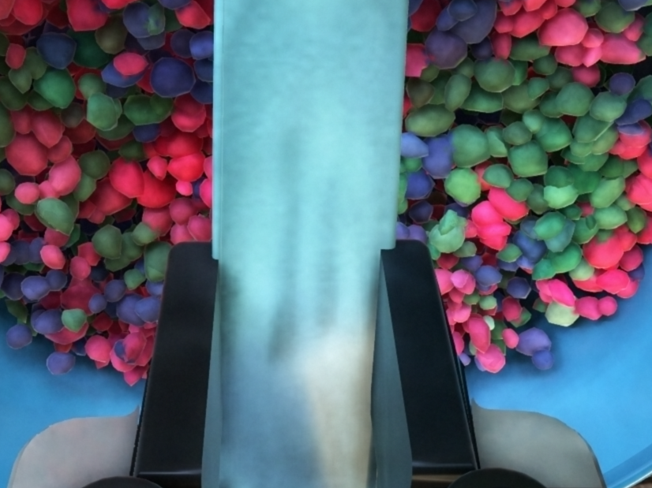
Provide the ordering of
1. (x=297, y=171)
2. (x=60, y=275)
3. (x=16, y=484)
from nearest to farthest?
(x=16, y=484) < (x=297, y=171) < (x=60, y=275)

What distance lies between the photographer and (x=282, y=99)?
0.105m

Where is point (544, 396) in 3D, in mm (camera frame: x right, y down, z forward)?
(45, 31, 195)

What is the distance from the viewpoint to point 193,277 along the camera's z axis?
10.8cm

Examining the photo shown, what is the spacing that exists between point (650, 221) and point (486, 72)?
45 millimetres

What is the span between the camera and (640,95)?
15.7cm

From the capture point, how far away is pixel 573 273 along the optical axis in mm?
180

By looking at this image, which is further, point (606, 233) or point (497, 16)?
point (606, 233)

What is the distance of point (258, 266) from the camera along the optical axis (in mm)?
112

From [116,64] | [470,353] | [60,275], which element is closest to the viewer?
[116,64]

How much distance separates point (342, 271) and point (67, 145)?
0.068 m

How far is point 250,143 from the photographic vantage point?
106mm

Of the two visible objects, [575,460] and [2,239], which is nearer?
[575,460]

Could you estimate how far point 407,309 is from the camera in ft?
0.343

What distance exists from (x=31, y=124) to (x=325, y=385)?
0.071 meters

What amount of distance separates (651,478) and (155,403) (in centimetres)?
60.8

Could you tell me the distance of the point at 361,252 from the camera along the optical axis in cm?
11.3

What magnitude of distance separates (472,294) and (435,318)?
8.2 cm

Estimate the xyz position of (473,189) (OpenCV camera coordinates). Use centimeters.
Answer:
(2.7, -1.0, 17.2)

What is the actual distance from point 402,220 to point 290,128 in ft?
0.246

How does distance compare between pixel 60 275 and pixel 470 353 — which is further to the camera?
pixel 470 353

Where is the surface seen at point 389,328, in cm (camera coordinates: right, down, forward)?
(0.7, 0.9, 10.4)

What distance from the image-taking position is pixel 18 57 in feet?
0.457
